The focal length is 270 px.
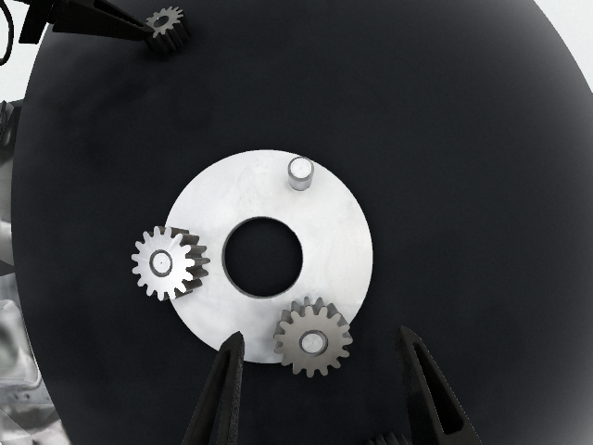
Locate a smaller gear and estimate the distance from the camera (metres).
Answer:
(175, 21), 0.159 metres

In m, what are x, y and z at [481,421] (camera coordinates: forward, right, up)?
(0.151, 0.168, -0.180)

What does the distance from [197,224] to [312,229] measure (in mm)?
72

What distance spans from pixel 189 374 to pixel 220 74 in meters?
0.23

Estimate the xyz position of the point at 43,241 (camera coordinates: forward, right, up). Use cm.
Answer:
(16.7, -23.5, -1.8)

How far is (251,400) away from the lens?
157mm

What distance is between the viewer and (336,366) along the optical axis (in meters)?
0.13

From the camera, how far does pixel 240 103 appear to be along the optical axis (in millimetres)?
177

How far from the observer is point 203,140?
0.17 metres

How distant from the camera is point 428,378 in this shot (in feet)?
0.28

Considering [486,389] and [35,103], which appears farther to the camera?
[35,103]

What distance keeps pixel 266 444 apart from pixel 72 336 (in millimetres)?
186

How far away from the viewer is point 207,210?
0.16 m

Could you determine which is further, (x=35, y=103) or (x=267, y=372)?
(x=35, y=103)

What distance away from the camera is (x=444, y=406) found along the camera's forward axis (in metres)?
0.07

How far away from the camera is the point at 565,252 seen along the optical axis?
0.544 feet

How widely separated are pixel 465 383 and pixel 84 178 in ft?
1.17
